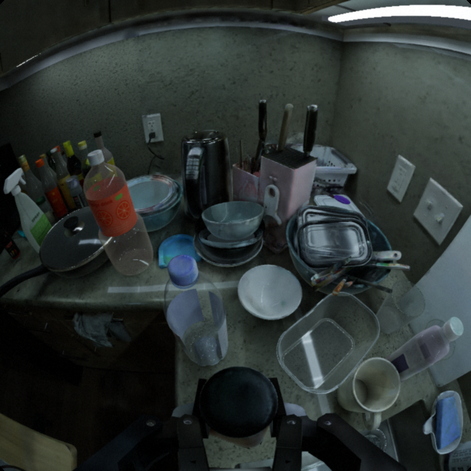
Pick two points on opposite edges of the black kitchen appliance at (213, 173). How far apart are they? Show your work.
True span ≈ 13.6 cm
Opposite edges: (182, 175), (230, 172)
Span in the image = sqrt((230 - 182)^2 + (175 - 172)^2) = 48 px
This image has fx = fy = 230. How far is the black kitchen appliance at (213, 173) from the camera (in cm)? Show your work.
Depth = focal length * true span / span in the image = 230 * 13.6 / 48 = 65.2 cm
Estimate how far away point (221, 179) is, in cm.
60.4
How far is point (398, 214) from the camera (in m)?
0.53
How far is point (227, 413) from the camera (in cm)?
8.9
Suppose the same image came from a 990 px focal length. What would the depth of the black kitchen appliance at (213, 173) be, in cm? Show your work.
Depth = focal length * true span / span in the image = 990 * 13.6 / 48 = 280.5 cm
